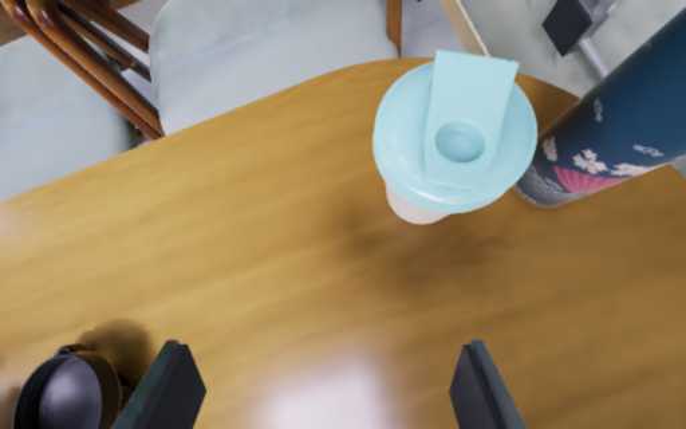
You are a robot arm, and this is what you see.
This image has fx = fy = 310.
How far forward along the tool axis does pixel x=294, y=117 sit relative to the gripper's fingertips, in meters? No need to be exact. 0.29 meters
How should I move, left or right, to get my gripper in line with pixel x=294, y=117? left
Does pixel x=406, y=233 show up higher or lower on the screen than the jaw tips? higher
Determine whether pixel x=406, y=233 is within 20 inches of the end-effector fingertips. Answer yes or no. yes
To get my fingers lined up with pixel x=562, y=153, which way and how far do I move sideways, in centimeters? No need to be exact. right by 16 centimeters
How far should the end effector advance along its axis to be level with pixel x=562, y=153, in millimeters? 148 millimeters
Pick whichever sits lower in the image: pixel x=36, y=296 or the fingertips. the fingertips
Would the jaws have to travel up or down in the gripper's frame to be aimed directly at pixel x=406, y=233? down
